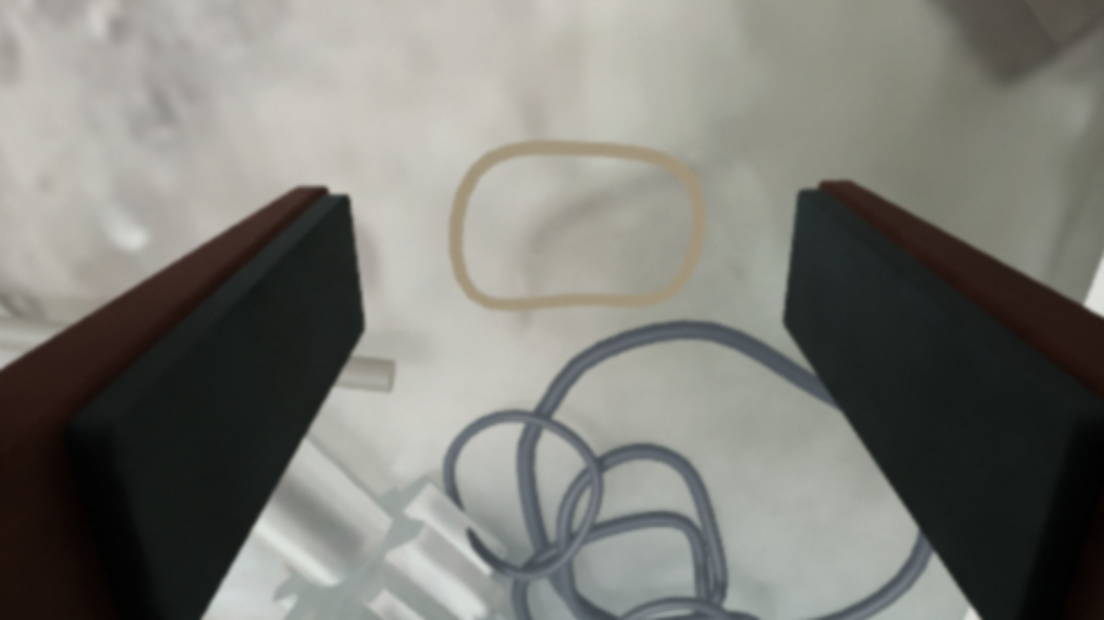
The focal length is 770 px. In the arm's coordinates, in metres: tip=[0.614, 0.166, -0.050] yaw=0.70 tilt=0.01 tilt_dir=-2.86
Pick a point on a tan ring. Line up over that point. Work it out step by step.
Tan ring: at (686, 177)
Going straight down, the gripper lands at: (571, 203)
Error right in the picture ~ 0.019 m
Error up in the picture ~ 0.005 m
Picture right, in the arm's axes = (cos(yaw), sin(yaw)) = (cos(0.70), sin(0.70)) = (0.765, 0.644)
Picture up, in the arm's axes = (-sin(yaw), cos(yaw)) = (-0.644, 0.765)
Move = error right * picture right + error up * picture up = 0.019 * (0.765, 0.644) + 0.005 * (-0.644, 0.765) = (0.011, 0.016) m
Target = tip + move = (0.614, 0.166) + (0.011, 0.016) = (0.625, 0.182) m
Distance to move = sqrt(0.011**2 + 0.016**2) = 0.019 m
Lined up before the move (within 0.02 m)? 0.019 < 0.02, so yes
